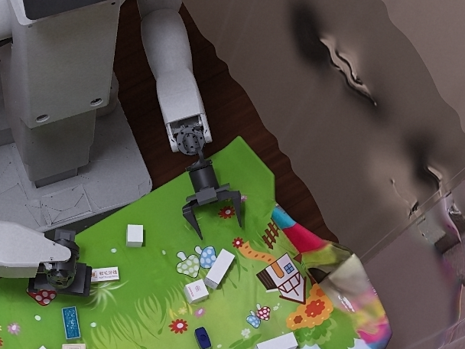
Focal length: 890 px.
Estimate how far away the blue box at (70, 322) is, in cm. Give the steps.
Physical span ≈ 7.3 cm
Edge pixels: (68, 307), (73, 340)
Span in the image = sqrt((73 - 68)^2 + (340 - 307)^2) = 33 px
Depth = focal length * physical span / span in the image = 890 * 7.3 / 33 = 196.9 cm
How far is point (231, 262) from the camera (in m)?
2.018
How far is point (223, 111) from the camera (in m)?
2.851
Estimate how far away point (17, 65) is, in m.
1.702
